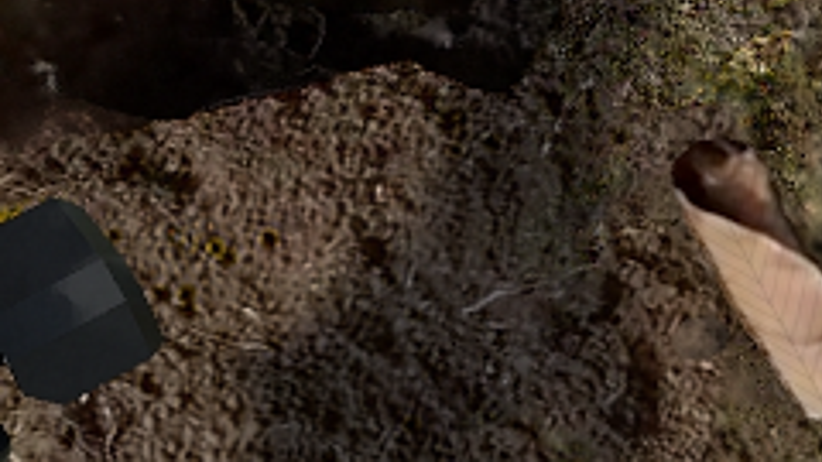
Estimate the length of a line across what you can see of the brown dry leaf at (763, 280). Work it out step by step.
Physical span ~ 2.7 cm
Edge pixels: (729, 301), (811, 252)
Span in the image = sqrt((811 - 729)**2 + (301 - 252)**2) = 96 px
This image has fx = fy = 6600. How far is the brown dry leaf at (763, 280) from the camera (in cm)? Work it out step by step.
Depth = focal length * physical span / span in the image = 6600 * 2.7 / 96 = 185.6 cm
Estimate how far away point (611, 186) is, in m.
1.87
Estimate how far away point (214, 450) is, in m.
1.83
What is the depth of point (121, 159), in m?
1.88
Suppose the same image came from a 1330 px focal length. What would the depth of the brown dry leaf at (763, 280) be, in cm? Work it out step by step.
Depth = focal length * physical span / span in the image = 1330 * 2.7 / 96 = 37.4 cm
